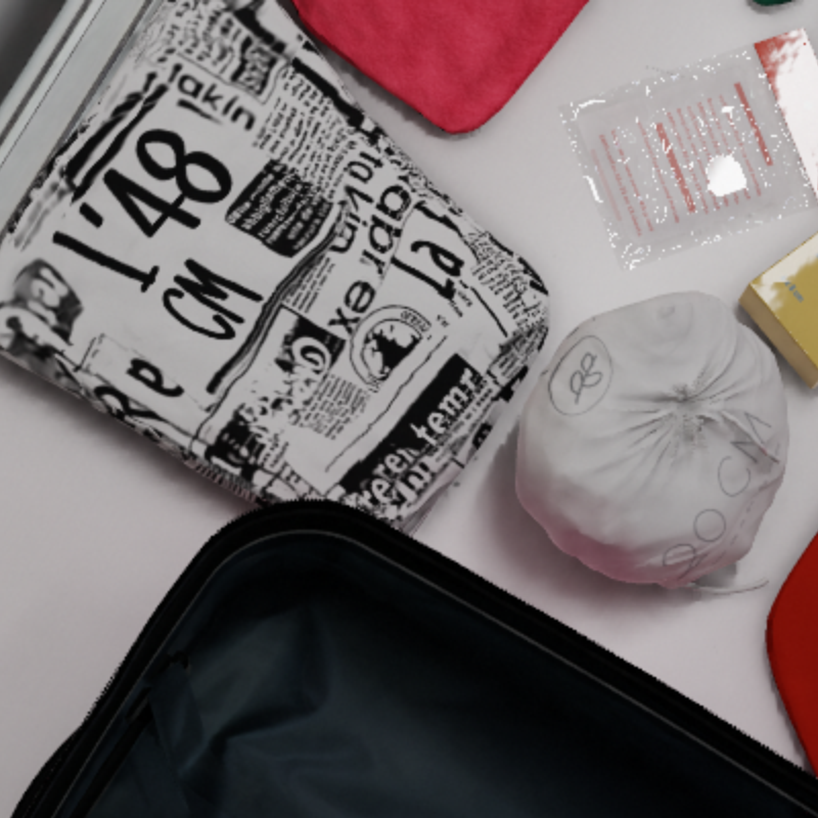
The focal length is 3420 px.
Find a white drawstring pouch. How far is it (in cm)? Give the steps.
Position in the image: (665, 395)
Opposite edges: (632, 582), (675, 292)
Apparent size = sqrt((675 - 632)**2 + (582 - 292)**2) = 293 px
Actual size ~ 15.8 cm
Depth = focal length * actual size / apparent size = 3420 * 15.8 / 293 = 184.4 cm
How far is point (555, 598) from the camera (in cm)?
187.4
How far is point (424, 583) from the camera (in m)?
1.777
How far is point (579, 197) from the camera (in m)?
1.930
